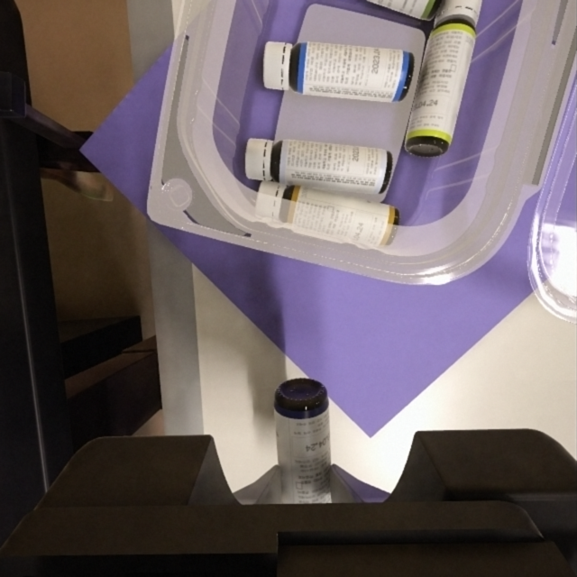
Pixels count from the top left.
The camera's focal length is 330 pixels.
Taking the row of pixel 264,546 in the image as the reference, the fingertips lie above it.
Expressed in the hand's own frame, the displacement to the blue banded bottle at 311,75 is 5 mm to the right, 171 mm up and 97 mm forward.
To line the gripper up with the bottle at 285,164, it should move 9 mm to the left and 127 mm up.
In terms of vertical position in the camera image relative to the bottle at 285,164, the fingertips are further down.
